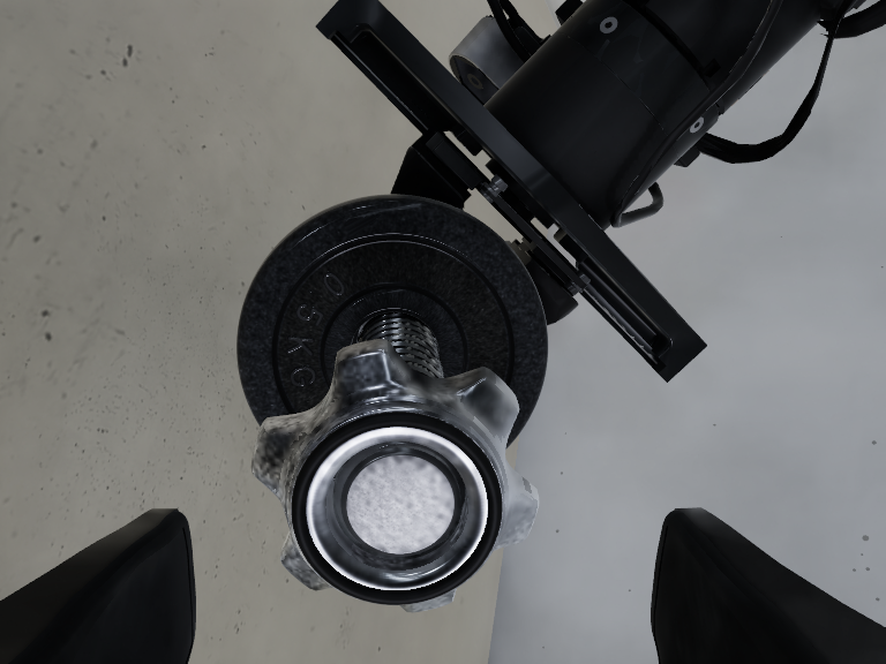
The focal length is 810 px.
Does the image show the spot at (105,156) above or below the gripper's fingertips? above
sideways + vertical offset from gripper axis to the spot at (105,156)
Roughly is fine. left by 15 centimeters; up by 4 centimeters
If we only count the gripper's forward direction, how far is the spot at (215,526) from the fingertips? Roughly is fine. 26 centimeters
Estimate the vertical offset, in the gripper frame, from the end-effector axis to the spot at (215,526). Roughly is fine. down by 15 centimeters
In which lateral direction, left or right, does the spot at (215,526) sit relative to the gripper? left
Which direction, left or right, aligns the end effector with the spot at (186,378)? left
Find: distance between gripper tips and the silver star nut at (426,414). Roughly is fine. 3 centimeters
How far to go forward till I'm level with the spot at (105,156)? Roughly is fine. 28 centimeters
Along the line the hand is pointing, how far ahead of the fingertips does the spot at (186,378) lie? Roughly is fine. 28 centimeters
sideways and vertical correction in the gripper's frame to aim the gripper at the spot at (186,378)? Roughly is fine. left by 13 centimeters; down by 7 centimeters
